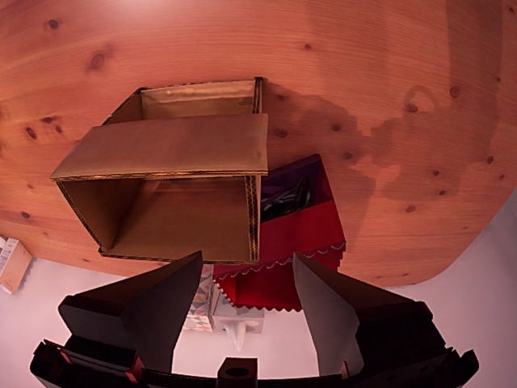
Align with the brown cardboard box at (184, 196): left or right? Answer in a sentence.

The answer is left.

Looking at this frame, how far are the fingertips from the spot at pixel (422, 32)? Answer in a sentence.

The gap is 31.3 cm.

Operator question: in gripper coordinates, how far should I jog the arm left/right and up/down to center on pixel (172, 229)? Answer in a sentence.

Move 7.5 cm left and 3.1 cm down.

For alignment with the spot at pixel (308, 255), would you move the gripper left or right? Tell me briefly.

Right, judging by the image.

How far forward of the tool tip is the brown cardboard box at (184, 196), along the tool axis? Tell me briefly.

Estimated 12.6 cm.

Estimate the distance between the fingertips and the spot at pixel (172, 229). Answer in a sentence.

The gap is 11.7 cm.

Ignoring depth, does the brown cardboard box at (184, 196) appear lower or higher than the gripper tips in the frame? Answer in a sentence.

In the frame, the brown cardboard box at (184, 196) appears higher than the gripper tips.

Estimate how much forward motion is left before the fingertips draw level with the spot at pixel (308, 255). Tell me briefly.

Estimated 8.5 cm.

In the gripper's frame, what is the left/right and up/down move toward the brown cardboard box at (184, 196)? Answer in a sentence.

Move 7.2 cm left and 1.5 cm down.

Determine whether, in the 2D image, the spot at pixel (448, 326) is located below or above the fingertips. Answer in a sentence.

In the 2D image, the spot at pixel (448, 326) is below the fingertips.

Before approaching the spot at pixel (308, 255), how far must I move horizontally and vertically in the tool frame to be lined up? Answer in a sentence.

Move 5.6 cm right and 5.9 cm down.

